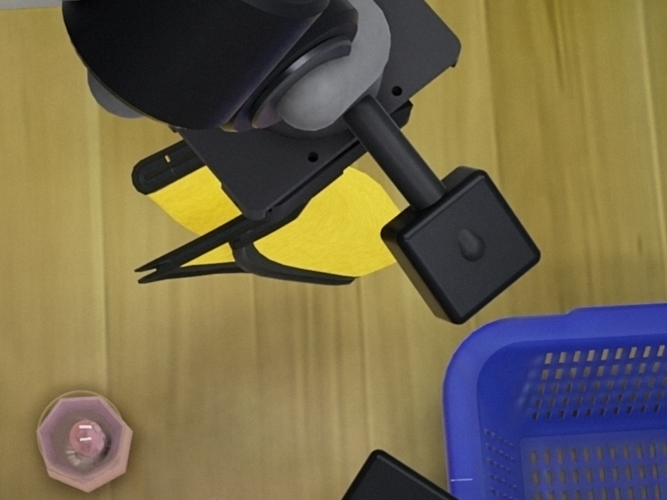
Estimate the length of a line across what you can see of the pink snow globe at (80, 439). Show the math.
Real span ≈ 4.3 cm
Edge pixels: (44, 460), (121, 418)
Span in the image = √((121 - 44)² + (460 - 418)²) = 88 px
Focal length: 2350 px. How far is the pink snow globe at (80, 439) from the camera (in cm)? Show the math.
Distance from the camera = focal length × real span / span in the image = 2350 × 4.3 / 88 = 114.8 cm
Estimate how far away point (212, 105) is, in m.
0.69
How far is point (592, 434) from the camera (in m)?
1.22
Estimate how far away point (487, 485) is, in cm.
111.7
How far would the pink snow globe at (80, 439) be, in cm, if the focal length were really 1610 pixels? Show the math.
Distance from the camera = focal length × real span / span in the image = 1610 × 4.3 / 88 = 78.7 cm
